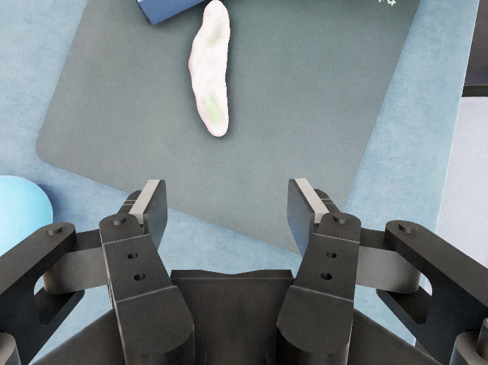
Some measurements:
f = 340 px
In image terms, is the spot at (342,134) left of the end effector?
no
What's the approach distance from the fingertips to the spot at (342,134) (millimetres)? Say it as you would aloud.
one hundred twenty-four millimetres
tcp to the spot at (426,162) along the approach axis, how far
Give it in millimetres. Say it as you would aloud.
one hundred eighteen millimetres
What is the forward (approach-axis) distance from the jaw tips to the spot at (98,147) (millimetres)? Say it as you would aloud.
one hundred twenty-two millimetres
